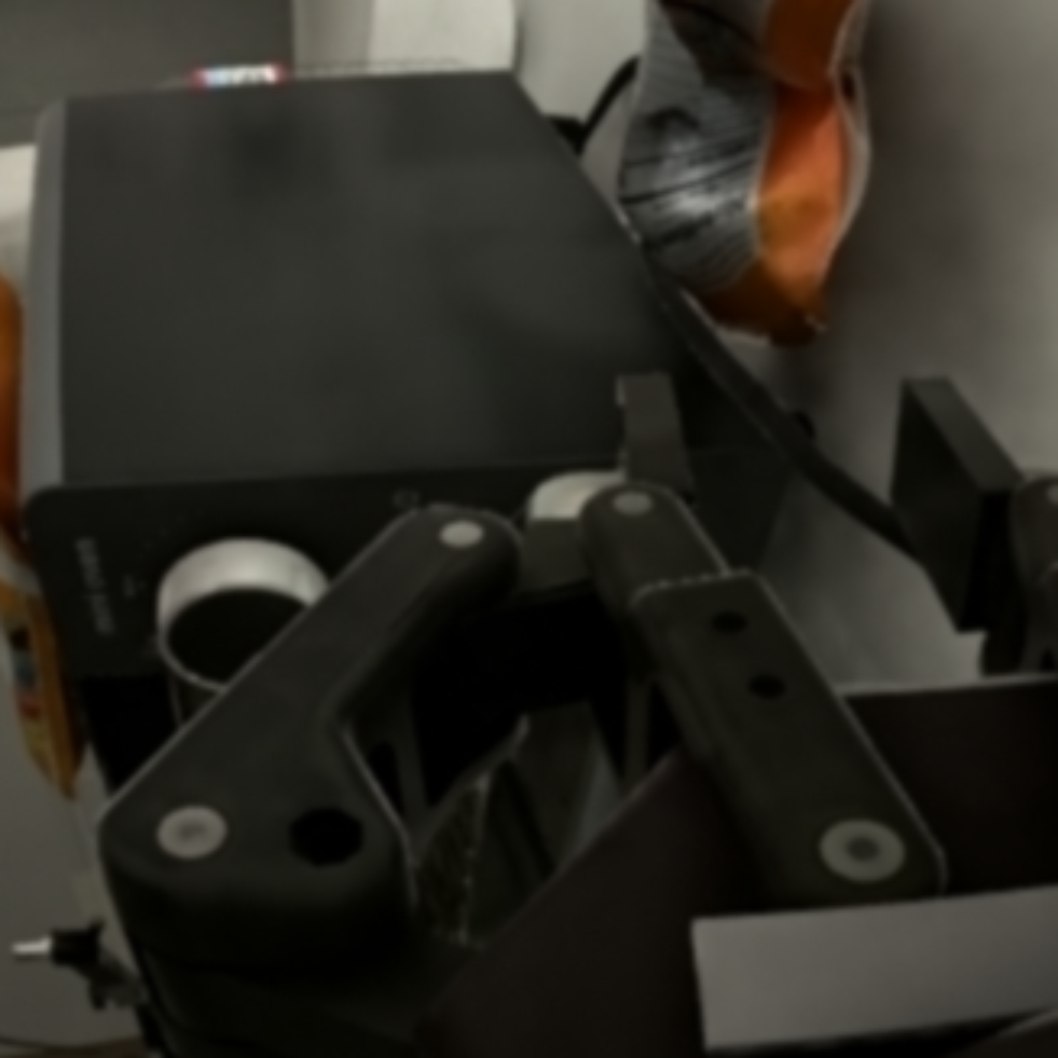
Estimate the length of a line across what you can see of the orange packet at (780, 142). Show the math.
Physical size ~ 5.5 cm
Opposite edges: (627, 127), (870, 151)
Size in the image = sqrt((870 - 627)**2 + (151 - 127)**2) = 244 px
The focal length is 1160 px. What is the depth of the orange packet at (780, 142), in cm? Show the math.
Distance from the camera = focal length * physical size / size in the image = 1160 * 5.5 / 244 = 26.1 cm
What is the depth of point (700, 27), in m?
0.25
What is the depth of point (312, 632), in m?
0.10
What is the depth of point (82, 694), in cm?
29.1
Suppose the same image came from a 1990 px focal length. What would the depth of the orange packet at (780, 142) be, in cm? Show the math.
Distance from the camera = focal length * physical size / size in the image = 1990 * 5.5 / 244 = 44.9 cm
